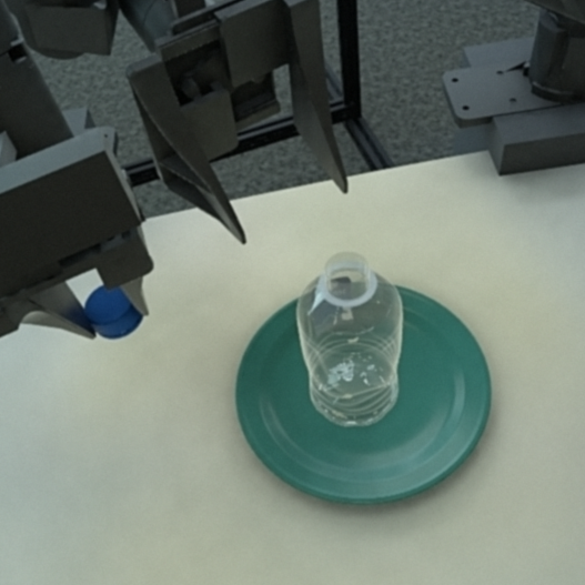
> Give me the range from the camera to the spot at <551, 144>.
approx. 557 mm
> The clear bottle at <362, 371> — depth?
approx. 386 mm
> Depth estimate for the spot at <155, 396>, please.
approx. 484 mm
